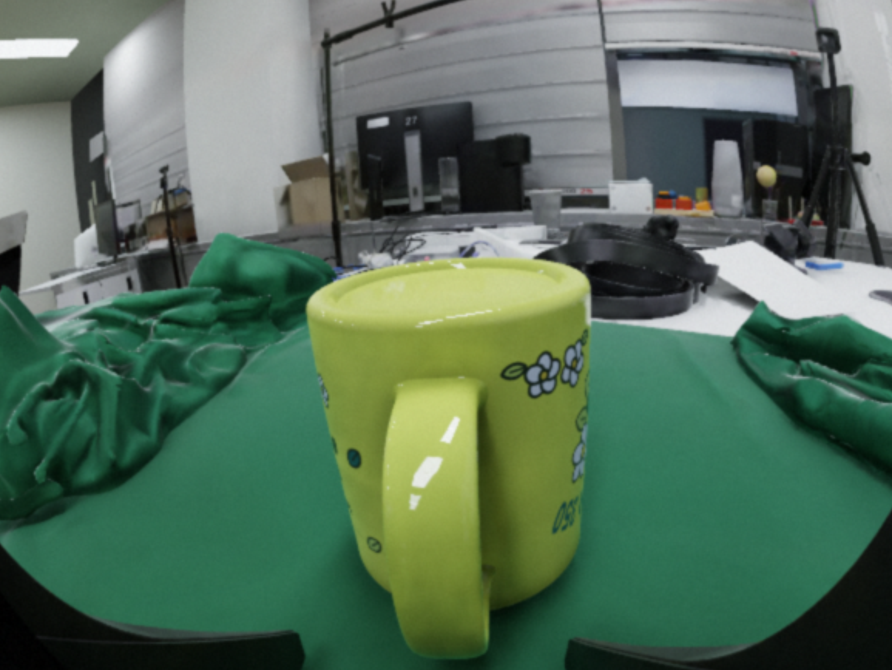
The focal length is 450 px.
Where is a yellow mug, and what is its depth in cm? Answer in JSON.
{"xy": [491, 473], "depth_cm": 10.5}
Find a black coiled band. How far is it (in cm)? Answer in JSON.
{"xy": [678, 274], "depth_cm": 47.1}
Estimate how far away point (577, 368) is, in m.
0.113
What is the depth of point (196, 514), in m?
0.170
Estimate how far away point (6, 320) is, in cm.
17.9
